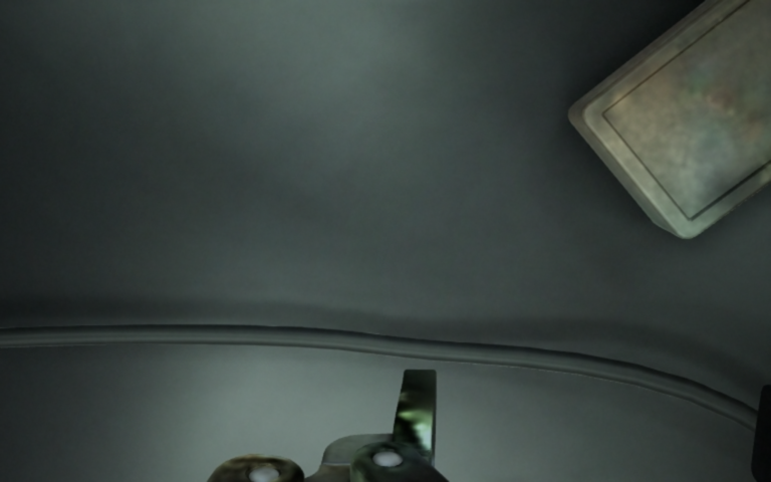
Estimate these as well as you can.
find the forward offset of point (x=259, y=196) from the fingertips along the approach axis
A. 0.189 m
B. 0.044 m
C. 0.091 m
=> C. 0.091 m
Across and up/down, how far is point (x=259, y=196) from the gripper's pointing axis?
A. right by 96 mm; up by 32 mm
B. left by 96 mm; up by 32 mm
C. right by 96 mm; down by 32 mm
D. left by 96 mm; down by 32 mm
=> B. left by 96 mm; up by 32 mm
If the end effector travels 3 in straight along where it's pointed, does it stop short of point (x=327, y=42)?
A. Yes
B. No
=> A. Yes
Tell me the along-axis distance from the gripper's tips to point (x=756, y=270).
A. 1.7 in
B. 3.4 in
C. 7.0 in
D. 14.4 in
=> B. 3.4 in
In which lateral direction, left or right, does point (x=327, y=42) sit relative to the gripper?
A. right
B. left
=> B. left
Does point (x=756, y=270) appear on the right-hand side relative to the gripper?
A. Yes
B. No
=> A. Yes
